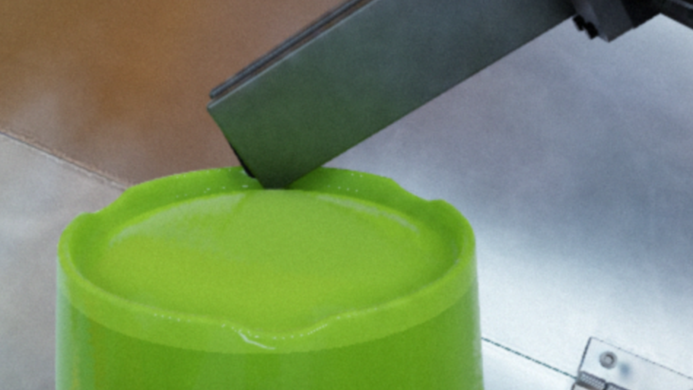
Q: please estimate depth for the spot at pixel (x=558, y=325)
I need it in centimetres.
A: Around 38.9 cm.
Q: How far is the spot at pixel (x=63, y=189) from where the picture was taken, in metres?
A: Depth: 0.407 m.
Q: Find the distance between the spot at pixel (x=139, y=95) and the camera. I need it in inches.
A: About 16.9 in.
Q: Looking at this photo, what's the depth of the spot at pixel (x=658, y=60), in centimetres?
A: Approximately 44.8 cm.
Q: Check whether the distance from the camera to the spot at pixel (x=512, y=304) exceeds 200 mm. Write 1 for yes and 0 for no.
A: 1
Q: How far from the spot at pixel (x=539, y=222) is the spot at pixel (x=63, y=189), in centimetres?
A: 21.9 cm or so.
